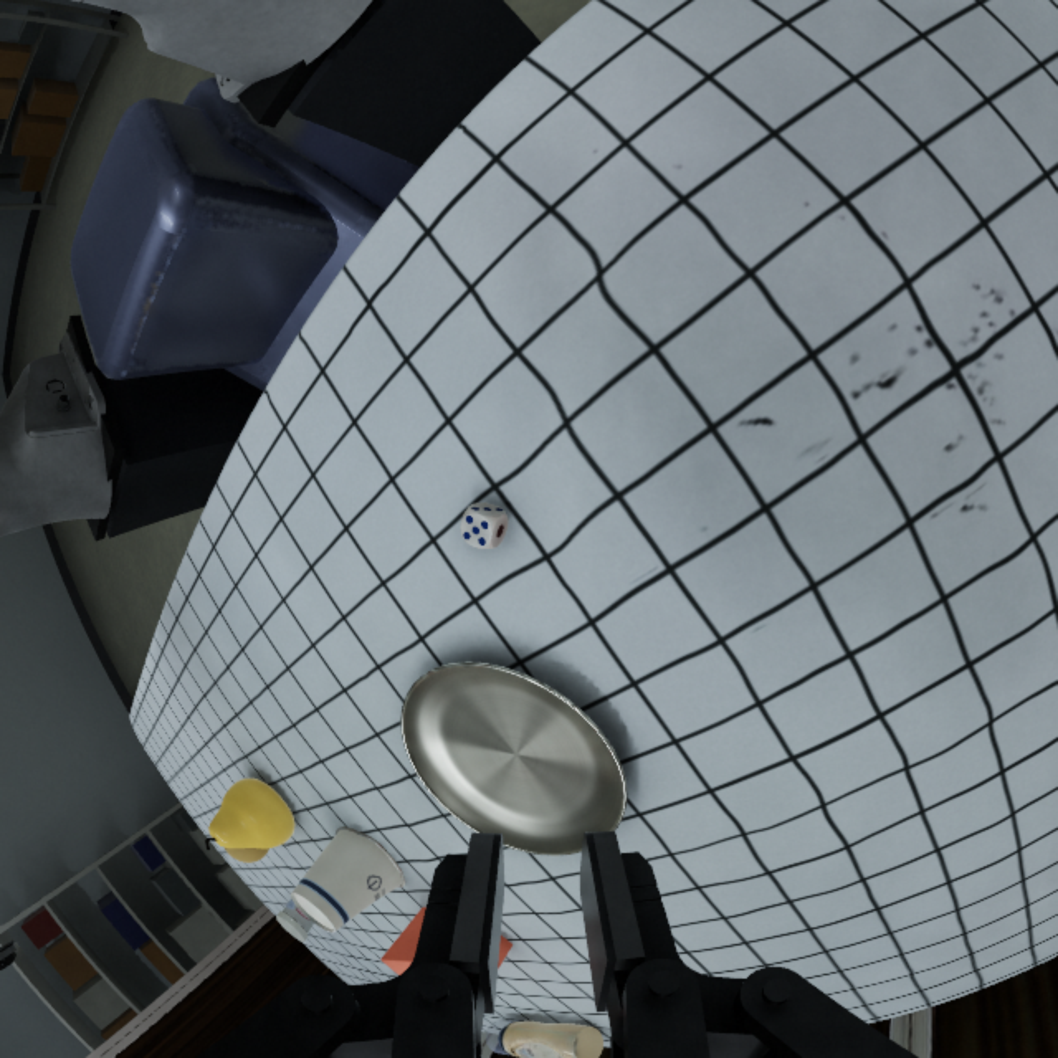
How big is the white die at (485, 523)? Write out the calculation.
Actual size ≈ 2.1 cm
Endpoints: (485, 502), (485, 548)
Size in pixels = 548 - 502 = 46 px
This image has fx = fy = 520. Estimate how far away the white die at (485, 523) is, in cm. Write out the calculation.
Distance = focal length * actual size / size in pixels = 520 * 2.1 / 46 = 23.7 cm
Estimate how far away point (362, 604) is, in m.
0.292
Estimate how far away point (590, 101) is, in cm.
16.4
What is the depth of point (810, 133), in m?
0.135
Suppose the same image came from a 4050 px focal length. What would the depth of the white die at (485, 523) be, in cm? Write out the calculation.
Distance = focal length * actual size / size in pixels = 4050 * 2.1 / 46 = 184.9 cm
